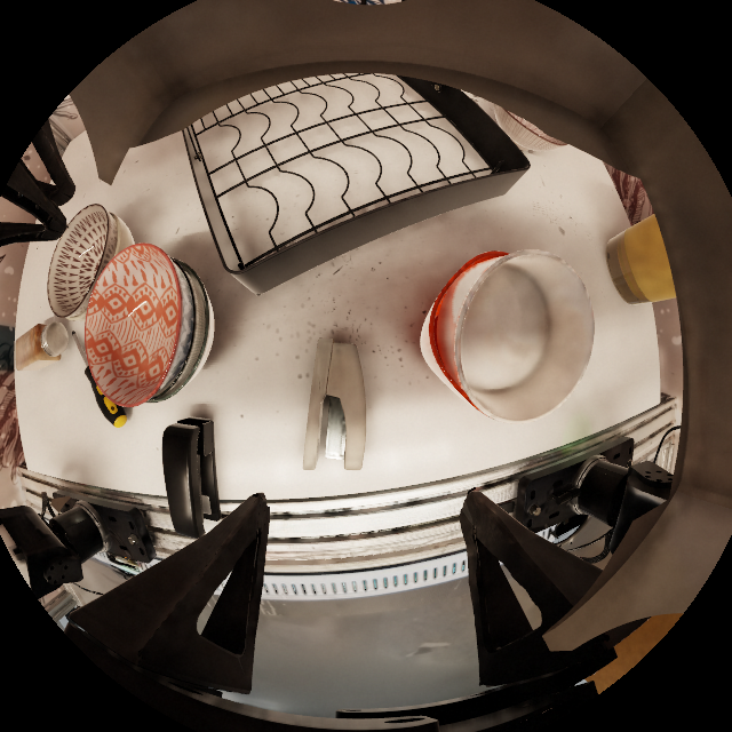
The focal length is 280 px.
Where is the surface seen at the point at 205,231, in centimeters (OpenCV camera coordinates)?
(-16.6, -13.9, 23.0)

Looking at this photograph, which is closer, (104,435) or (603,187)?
(104,435)

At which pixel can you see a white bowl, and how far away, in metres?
(533, 364), 0.195 metres

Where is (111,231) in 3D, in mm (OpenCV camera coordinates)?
(-224, -118, 150)

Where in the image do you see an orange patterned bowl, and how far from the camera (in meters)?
(136, 281), 0.167 meters

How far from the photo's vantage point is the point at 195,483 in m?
0.182

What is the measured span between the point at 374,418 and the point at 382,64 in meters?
0.238

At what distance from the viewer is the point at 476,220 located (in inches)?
9.85

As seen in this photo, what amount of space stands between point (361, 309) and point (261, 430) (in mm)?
140

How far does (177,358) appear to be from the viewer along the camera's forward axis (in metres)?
0.147

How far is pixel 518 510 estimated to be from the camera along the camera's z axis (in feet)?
0.753

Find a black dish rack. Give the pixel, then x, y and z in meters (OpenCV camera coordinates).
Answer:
(504, 154), at (0.142, -0.215, 0.200)

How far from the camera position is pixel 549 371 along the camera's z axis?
18.0cm

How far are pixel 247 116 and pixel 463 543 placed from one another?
58.0 centimetres

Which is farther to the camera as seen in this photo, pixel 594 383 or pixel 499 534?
pixel 594 383

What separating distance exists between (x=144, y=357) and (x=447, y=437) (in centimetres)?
27.9

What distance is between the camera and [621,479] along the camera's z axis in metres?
0.169

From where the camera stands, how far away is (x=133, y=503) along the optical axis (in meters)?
0.225

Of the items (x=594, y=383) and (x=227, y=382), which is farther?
(x=594, y=383)

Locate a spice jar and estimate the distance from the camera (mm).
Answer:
(56, 359), 199 mm

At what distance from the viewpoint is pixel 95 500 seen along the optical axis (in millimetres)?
196
